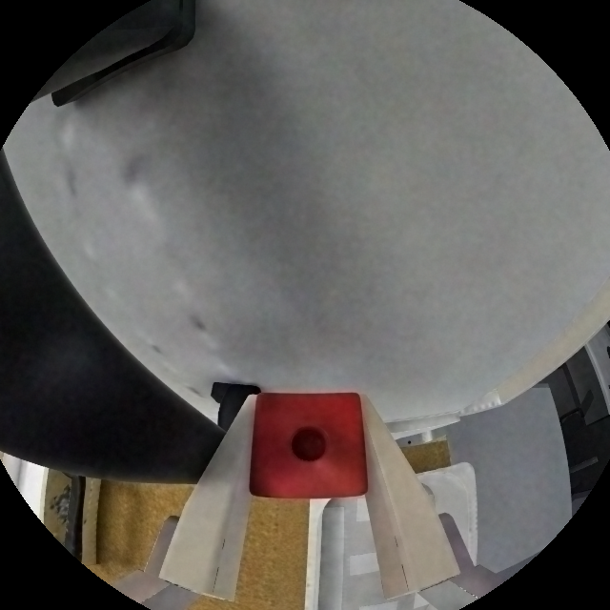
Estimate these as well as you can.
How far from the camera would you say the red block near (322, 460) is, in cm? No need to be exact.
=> 6 centimeters
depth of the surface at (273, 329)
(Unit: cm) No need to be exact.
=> 9 centimeters
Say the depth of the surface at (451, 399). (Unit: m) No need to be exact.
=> 0.18 meters
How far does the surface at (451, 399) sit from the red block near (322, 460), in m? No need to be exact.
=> 0.18 meters
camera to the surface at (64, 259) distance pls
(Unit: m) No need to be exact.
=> 0.06 meters
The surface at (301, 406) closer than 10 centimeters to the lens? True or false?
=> true
